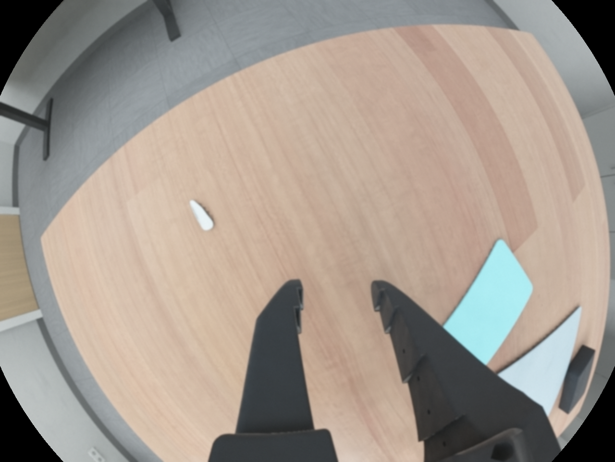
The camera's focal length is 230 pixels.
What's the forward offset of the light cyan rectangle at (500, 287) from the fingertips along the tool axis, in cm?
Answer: 2.2
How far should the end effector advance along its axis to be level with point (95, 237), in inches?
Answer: 1.5
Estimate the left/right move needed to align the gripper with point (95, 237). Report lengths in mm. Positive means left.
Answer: 169
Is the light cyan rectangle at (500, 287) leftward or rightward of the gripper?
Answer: right
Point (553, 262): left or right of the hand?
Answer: right
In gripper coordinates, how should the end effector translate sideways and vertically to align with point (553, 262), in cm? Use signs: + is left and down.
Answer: (-21.9, 2.5)
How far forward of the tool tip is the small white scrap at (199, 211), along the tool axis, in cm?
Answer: 4.5
